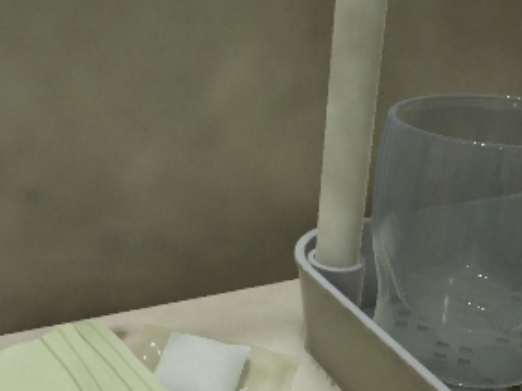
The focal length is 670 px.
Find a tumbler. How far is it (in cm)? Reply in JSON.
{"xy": [452, 249], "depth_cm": 19.8}
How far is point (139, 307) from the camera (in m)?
0.273
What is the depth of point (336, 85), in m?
0.202
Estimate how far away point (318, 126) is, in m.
0.269
